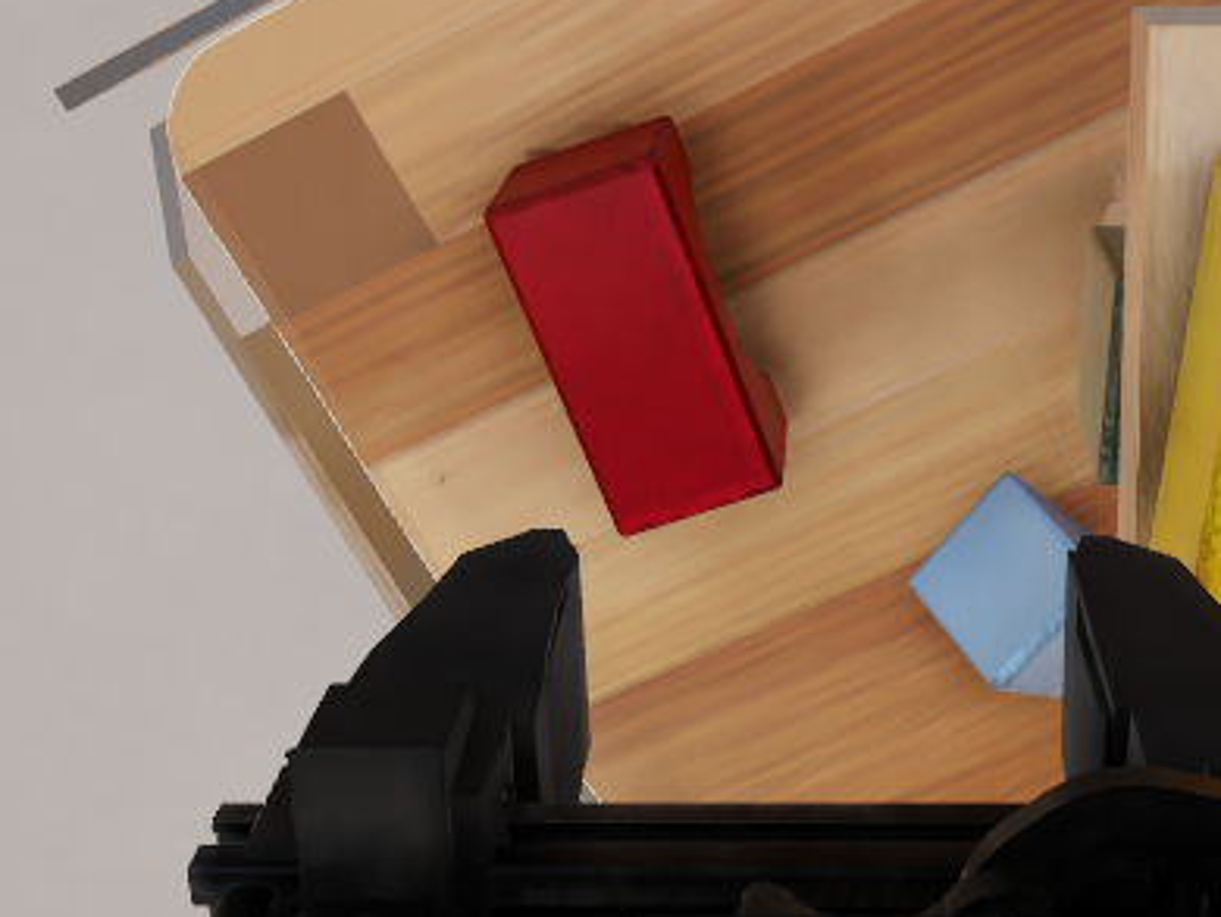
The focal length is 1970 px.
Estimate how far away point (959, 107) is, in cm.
33.3
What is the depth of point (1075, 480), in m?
0.360
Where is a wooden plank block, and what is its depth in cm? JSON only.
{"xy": [1206, 79], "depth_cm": 23.4}
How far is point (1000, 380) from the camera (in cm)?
35.3
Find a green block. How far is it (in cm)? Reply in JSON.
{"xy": [1109, 333], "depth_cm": 26.2}
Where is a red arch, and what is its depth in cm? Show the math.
Pixel: (649, 295)
Endpoints: (570, 147), (707, 510)
Size in pixels = sqrt((707 - 570)^2 + (510 - 147)^2) = 388 px
True size: about 6.4 cm
Depth = focal length * true size / size in pixels = 1970 * 6.4 / 388 = 32.5 cm
